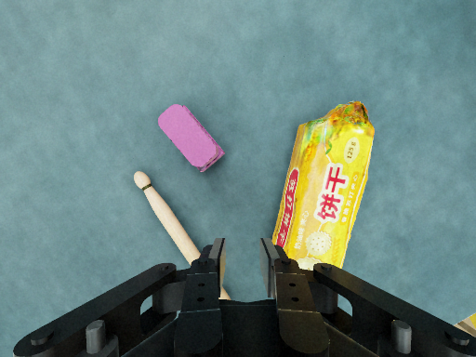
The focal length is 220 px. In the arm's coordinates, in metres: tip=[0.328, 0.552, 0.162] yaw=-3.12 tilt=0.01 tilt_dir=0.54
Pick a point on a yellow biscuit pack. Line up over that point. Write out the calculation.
Yellow biscuit pack: at (341, 156)
Where the gripper would land: (241, 219)
Gap right in the picture ≈ 0.083 m
Gap up in the picture ≈ 0.068 m
Picture right, in the arm's axes = (cos(yaw), sin(yaw)) = (cos(-3.12), sin(-3.12)) = (-1.000, -0.022)
Picture up, in the arm's axes = (-sin(yaw), cos(yaw)) = (0.022, -1.000)
Move = gap right × picture right + gap up × picture up = 0.083 × (-1.000, -0.022) + 0.068 × (0.022, -1.000) = (-0.082, -0.070) m
Target = tip + move = (0.328, 0.552) + (-0.082, -0.070) = (0.246, 0.482) m
Length of the move = √((-0.082)² + (-0.070)²) = 0.108 m
Lined up before moving (within 0.02 m)? 0.108 ≥ 0.02, so no
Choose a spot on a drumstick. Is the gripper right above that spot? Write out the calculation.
Drumstick: at (157, 205)
Where the gripper would land: (241, 219)
Gap right in the picture ≈ -0.088 m
Gap up in the picture ≈ 0.018 m
Picture right, in the arm's axes = (cos(yaw), sin(yaw)) = (cos(-3.12), sin(-3.12)) = (-1.000, -0.022)
Picture up, in the arm's axes = (-sin(yaw), cos(yaw)) = (0.022, -1.000)
Move = gap right × picture right + gap up × picture up = -0.088 × (-1.000, -0.022) + 0.018 × (0.022, -1.000) = (0.088, -0.016) m
Target = tip + move = (0.328, 0.552) + (0.088, -0.016) = (0.416, 0.536) m
Length of the move = √(0.088² + (-0.016)²) = 0.089 m
Lined up (within 0.02 m)? 0.089 ≥ 0.02, so no
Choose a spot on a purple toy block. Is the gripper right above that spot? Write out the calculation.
Purple toy block: at (198, 138)
Where the gripper would land: (241, 219)
Gap right in the picture ≈ -0.039 m
Gap up in the picture ≈ 0.085 m
Picture right, in the arm's axes = (cos(yaw), sin(yaw)) = (cos(-3.12), sin(-3.12)) = (-1.000, -0.022)
Picture up, in the arm's axes = (-sin(yaw), cos(yaw)) = (0.022, -1.000)
Move = gap right × picture right + gap up × picture up = -0.039 × (-1.000, -0.022) + 0.085 × (0.022, -1.000) = (0.041, -0.084) m
Target = tip + move = (0.328, 0.552) + (0.041, -0.084) = (0.369, 0.468) m
Length of the move = √(0.041² + (-0.084)²) = 0.093 m
Lined up (within 0.02 m)? 0.093 ≥ 0.02, so no
